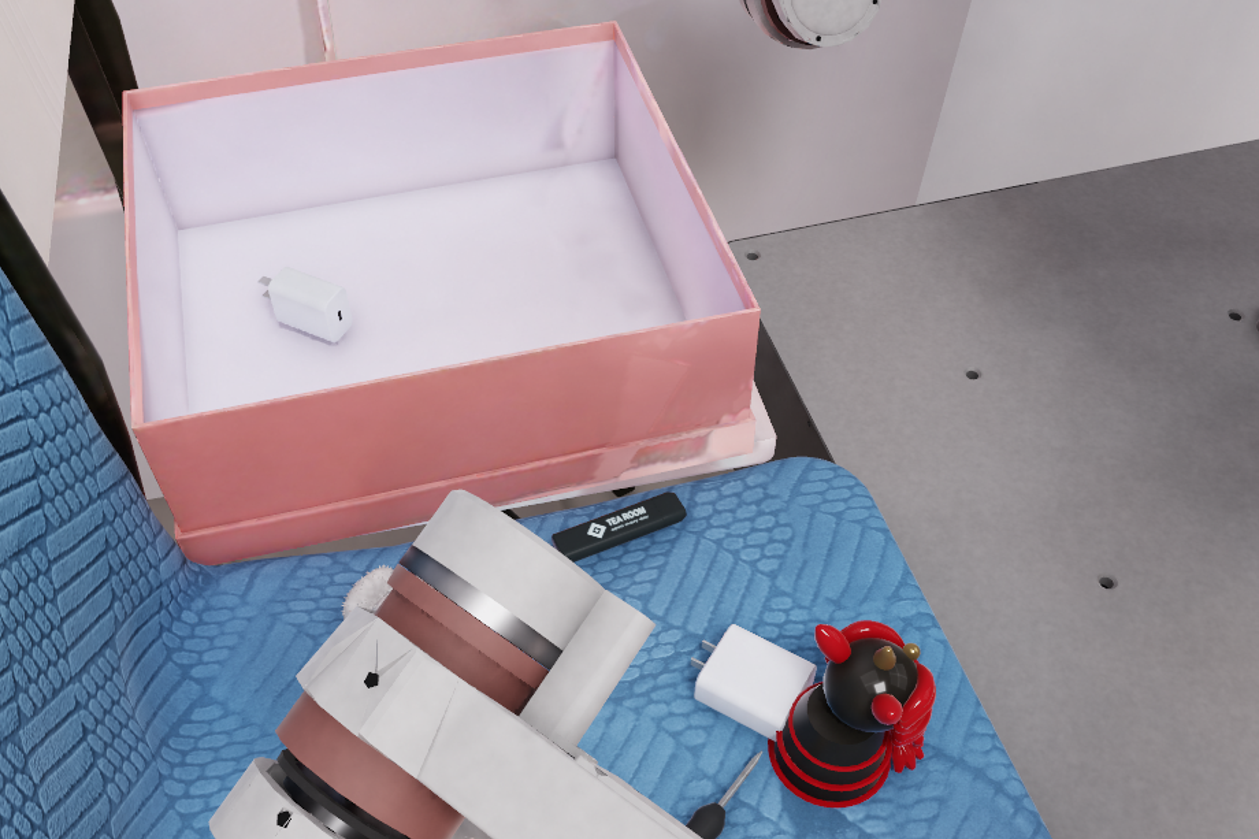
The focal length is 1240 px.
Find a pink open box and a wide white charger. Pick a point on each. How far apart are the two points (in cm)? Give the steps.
Pink open box: at (512, 200), depth ≈ 92.8 cm
Wide white charger: at (758, 680), depth ≈ 64.8 cm
Difference across the image ≈ 34.7 cm
Depth difference = 92.8 - 64.8 = 28.0 cm
Straight-line distance = √(difference across the image² + depth difference²) = √(34.7² + 28.0²) = 44.6 cm
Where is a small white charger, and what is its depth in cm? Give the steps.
Position in the image: (307, 294)
Edges: (268, 287), (351, 319)
Span in the image = √((351 - 268)² + (319 - 287)²) = 89 px
Real span ≈ 5.7 cm
Distance from the camera = focal length × real span / span in the image = 1240 × 5.7 / 89 = 79.4 cm
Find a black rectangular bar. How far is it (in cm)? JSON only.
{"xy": [569, 544], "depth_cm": 71.9}
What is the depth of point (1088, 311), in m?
0.938
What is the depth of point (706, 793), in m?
0.636
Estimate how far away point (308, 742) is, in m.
0.261
